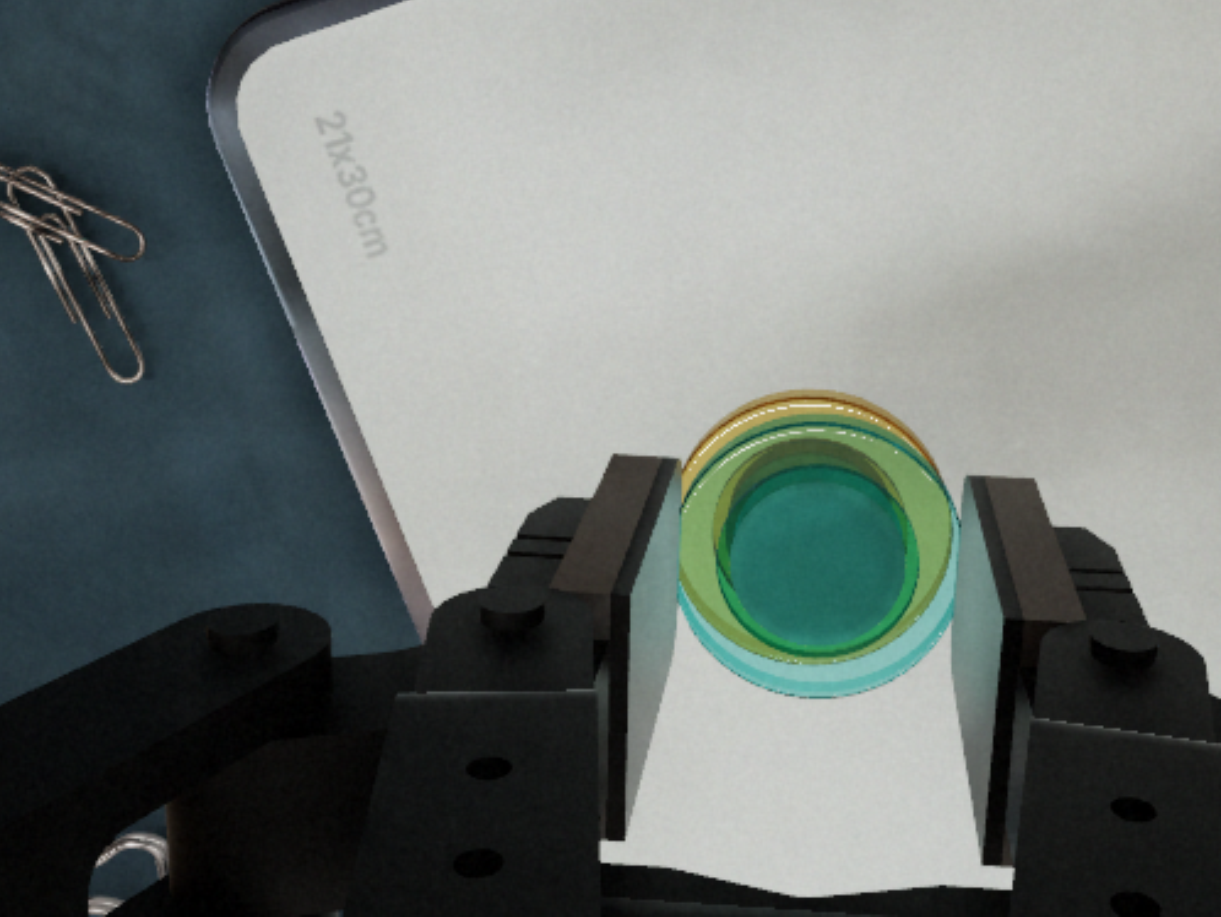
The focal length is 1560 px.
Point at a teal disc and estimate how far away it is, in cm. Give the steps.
Position in the image: (807, 577)
Edges: (818, 414), (818, 698)
Size in the image = 698 − 414 = 284 px
True size ≈ 3.1 cm
Distance from the camera = focal length × true size / size in the image = 1560 × 3.1 / 284 = 17.0 cm
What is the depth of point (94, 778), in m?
0.092
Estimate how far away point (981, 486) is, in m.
0.151
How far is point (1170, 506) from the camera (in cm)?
21.5
